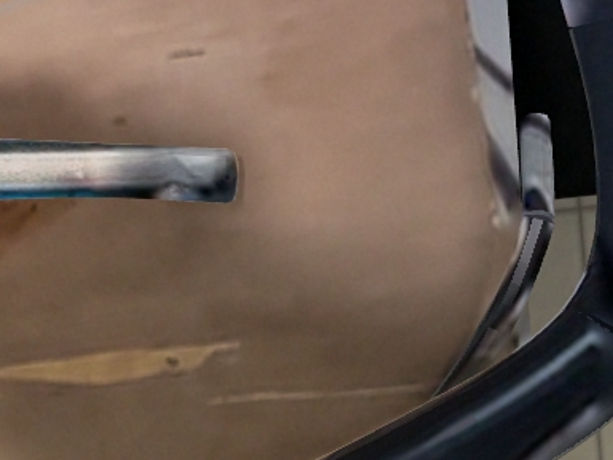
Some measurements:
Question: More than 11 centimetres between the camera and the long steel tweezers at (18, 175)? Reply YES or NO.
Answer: YES.

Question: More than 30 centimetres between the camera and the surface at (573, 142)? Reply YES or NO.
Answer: YES.

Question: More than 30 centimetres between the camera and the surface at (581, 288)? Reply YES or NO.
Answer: NO.

